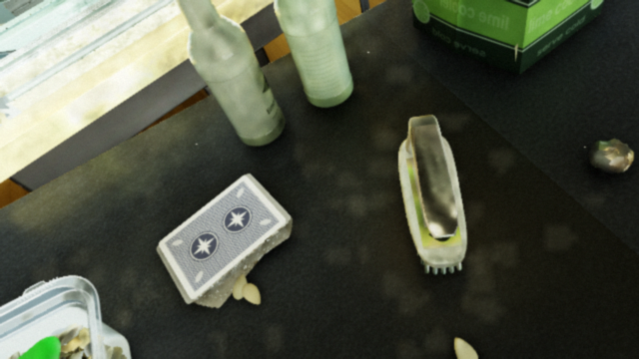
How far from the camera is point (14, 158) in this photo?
404mm

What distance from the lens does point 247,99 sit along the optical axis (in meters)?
0.325

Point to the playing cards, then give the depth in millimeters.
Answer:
(217,295), 298 millimeters

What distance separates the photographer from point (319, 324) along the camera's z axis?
272mm

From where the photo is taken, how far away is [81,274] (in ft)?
1.121

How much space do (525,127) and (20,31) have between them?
515 mm

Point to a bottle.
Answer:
(259, 111)

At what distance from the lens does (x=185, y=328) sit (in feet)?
0.961

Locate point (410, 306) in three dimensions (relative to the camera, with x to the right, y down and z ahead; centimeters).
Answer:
(6.0, 8.4, 26.4)

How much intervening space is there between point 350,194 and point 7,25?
0.436 m

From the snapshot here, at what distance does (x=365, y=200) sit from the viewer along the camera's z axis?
0.315m

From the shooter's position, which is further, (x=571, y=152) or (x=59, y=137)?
(x=59, y=137)

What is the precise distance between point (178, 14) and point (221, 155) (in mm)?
187

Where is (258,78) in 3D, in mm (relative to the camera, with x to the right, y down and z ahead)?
(-49, -81, 323)

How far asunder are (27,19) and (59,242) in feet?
0.880

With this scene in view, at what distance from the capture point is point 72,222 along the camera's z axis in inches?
14.84

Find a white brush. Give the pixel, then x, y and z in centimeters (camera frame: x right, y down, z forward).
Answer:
[441, 198], at (7.0, 1.1, 23.2)

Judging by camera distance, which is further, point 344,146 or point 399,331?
point 344,146

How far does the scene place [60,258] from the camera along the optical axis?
357mm
